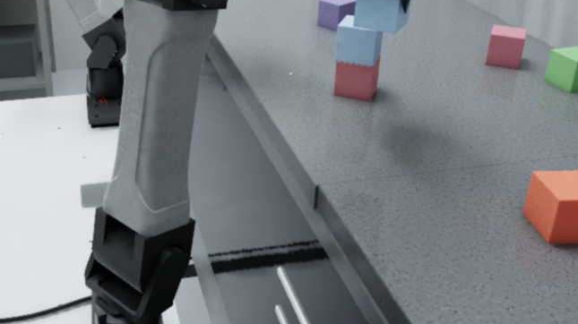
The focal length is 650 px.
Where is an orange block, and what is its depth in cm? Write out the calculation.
Location: (570, 201)
Endpoints: (568, 170), (569, 243)
Size in the image = √((569 - 568)² + (243 - 170)²) = 73 px
Physical size ≈ 7.5 cm
Depth = focal length · physical size / size in the image = 650 · 7.5 / 73 = 66.8 cm
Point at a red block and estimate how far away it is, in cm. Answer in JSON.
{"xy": [356, 81], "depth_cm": 96.3}
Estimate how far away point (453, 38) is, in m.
1.216
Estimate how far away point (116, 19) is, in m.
1.114
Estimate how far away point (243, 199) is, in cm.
119.5
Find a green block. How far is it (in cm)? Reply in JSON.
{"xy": [573, 73], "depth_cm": 98.3}
